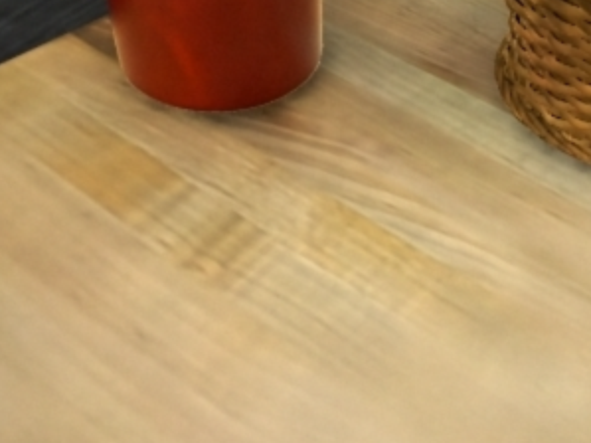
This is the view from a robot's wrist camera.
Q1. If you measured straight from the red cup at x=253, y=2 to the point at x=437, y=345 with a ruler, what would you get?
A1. About 13.2 cm

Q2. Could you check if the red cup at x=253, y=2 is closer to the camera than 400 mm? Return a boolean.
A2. True

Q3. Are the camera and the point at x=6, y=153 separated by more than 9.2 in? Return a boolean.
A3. True

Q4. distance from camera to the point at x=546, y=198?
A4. About 28.4 cm

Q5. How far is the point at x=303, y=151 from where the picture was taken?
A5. About 30.7 cm

